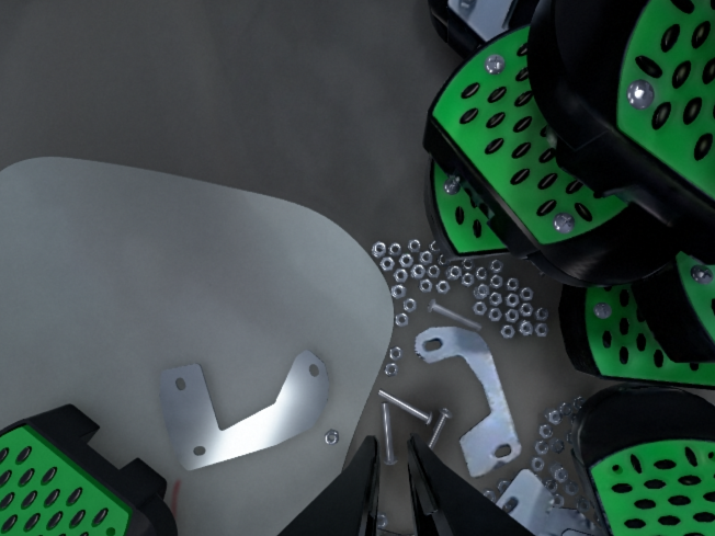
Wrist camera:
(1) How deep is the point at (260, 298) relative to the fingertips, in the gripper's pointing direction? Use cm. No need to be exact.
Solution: Along the tool axis, the point at (260, 298) sits beyond the tool tip by 3 centimeters.
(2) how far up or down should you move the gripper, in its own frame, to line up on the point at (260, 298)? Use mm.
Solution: In the end effector's frame, the vertical correction needed to align with the point at (260, 298) is 66 millimeters up.
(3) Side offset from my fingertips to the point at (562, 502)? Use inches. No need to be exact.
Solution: The off-center distance of the point at (562, 502) from the gripper centerline is 4 inches to the right.
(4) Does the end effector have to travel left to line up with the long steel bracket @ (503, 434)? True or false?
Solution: False
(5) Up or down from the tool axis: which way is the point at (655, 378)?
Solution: To aim directly at the point at (655, 378), the end effector must shift, in its own frame, up.
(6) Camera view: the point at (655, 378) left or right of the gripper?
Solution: Measured against the claw, the point at (655, 378) lies right.
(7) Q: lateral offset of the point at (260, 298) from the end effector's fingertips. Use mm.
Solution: The lateral offset of the point at (260, 298) from the gripper fingertips is 72 millimeters to the left.
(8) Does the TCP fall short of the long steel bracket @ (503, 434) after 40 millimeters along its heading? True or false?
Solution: False
